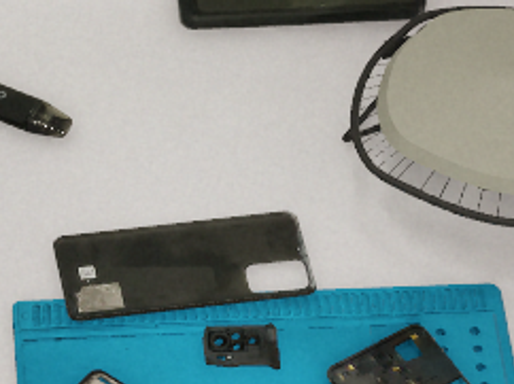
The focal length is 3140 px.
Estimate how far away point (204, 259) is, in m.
1.948
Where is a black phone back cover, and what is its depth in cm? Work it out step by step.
Pixel: (168, 274)
Edge pixels: (59, 279), (305, 252)
Apparent size = sqrt((305 - 59)**2 + (279 - 252)**2) = 247 px
Physical size ~ 15.4 cm
Distance from the camera = focal length * physical size / apparent size = 3140 * 15.4 / 247 = 195.8 cm
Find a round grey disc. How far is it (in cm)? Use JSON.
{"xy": [485, 62], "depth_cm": 189.4}
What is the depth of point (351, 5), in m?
2.059
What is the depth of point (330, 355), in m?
1.904
